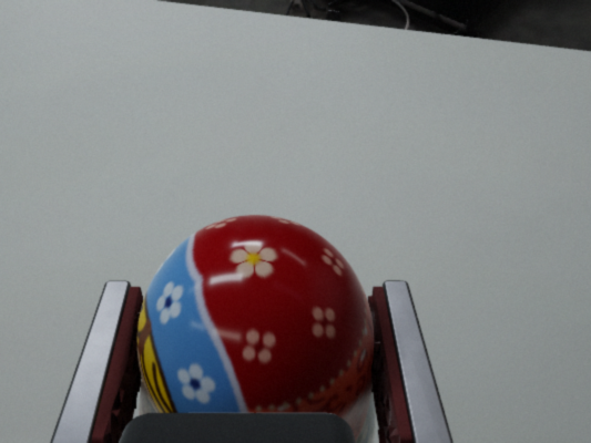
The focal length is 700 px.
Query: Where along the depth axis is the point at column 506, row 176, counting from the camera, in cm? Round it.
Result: 35 cm
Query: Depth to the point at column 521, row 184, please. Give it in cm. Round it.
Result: 35 cm
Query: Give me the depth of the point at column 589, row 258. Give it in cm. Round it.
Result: 32 cm
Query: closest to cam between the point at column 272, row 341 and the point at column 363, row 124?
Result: the point at column 272, row 341
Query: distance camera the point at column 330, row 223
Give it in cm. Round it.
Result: 33 cm
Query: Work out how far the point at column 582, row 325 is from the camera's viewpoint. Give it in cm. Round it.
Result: 30 cm
